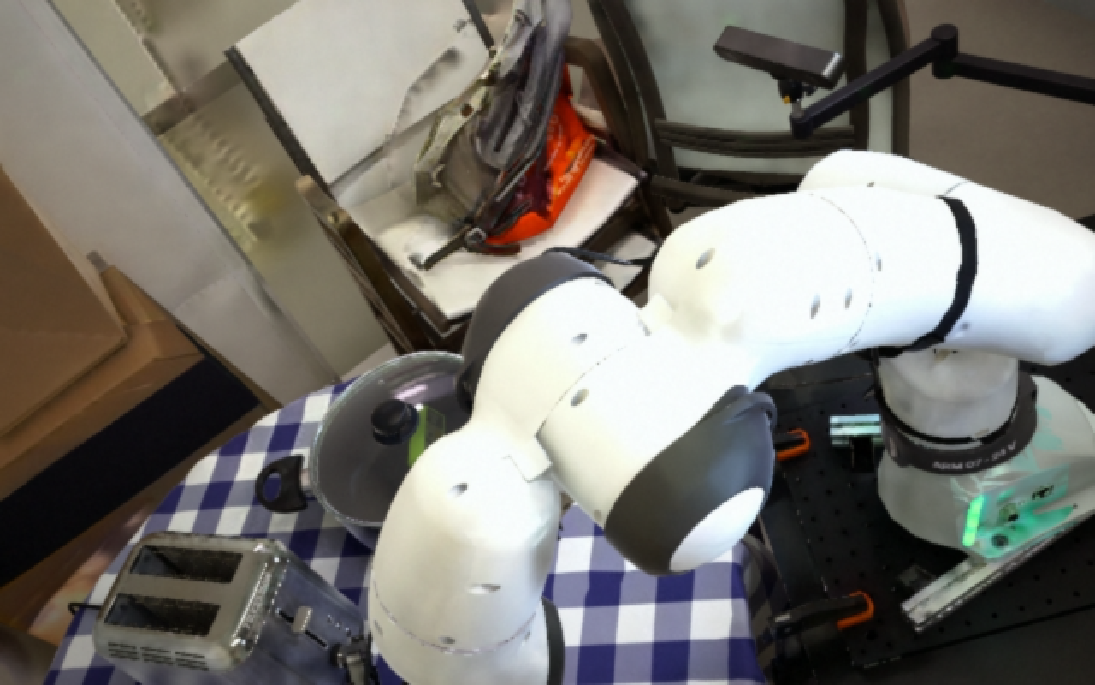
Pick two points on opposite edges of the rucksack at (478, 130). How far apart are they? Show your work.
True size ≈ 19.3 cm
Edge pixels: (434, 120), (542, 145)
Size in pixels = sqrt((542 - 434)^2 + (145 - 120)^2) = 111 px
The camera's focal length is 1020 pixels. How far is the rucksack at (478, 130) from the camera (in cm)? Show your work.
Distance from the camera = focal length * true size / size in pixels = 1020 * 19.3 / 111 = 177.4 cm
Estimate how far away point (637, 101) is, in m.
1.735
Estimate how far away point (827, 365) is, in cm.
121.4
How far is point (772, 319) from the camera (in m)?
0.567
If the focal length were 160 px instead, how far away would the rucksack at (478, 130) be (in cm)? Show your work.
Distance from the camera = focal length * true size / size in pixels = 160 * 19.3 / 111 = 27.8 cm
